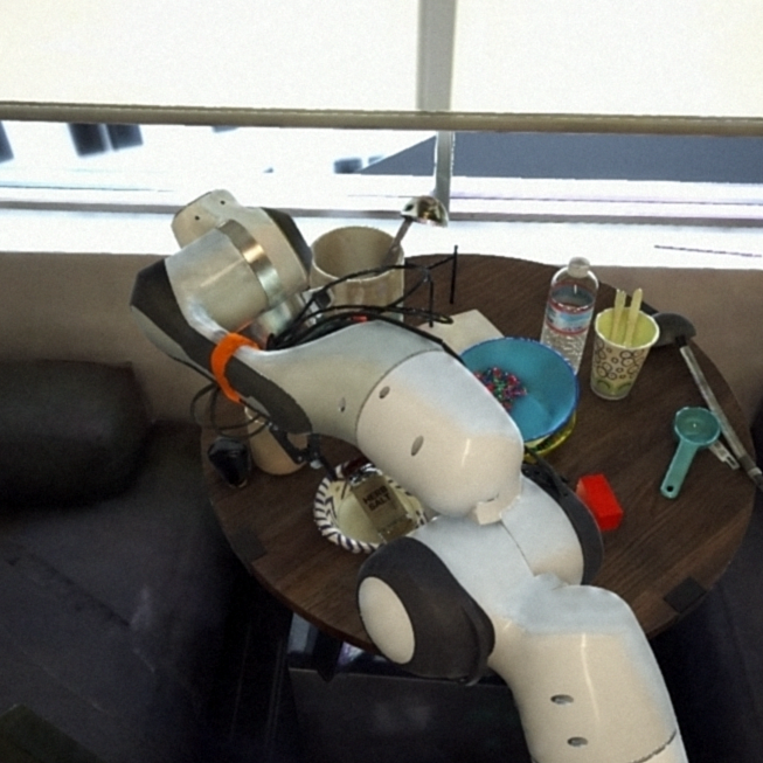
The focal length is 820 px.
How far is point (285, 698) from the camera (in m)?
1.949
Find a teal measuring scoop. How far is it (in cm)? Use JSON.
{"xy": [688, 429], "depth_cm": 114.6}
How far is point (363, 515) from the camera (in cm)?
104.3
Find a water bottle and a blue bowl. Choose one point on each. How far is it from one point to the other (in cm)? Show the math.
Water bottle: pixel (568, 306), depth ≈ 110.4 cm
Blue bowl: pixel (529, 366), depth ≈ 113.0 cm
Offset in the image plane ≈ 9.2 cm
Depth offset = 113.0 - 110.4 = 2.6 cm
Distance = √(offset in the image plane² + depth offset²) = √(9.2² + 2.6²) = 9.6 cm
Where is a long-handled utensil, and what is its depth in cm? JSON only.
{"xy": [675, 331], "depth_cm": 119.5}
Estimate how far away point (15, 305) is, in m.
1.856
